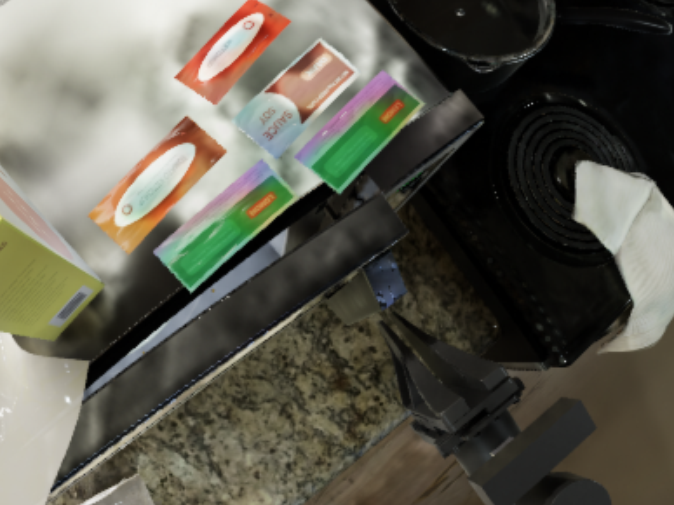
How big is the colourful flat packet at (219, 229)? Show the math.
Actual size ≈ 8.8 cm
Edge pixels: (172, 271), (280, 176)
Size in the image = √((280 − 172)² + (271 − 176)²) = 144 px
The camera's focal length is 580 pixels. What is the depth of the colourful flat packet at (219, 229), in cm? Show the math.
Distance = focal length × actual size ÷ size in the image = 580 × 8.8 ÷ 144 = 35.4 cm
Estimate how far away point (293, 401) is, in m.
0.625
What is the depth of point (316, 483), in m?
0.629
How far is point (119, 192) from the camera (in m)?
0.318
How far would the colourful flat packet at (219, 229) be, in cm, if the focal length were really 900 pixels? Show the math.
Distance = focal length × actual size ÷ size in the image = 900 × 8.8 ÷ 144 = 55.0 cm
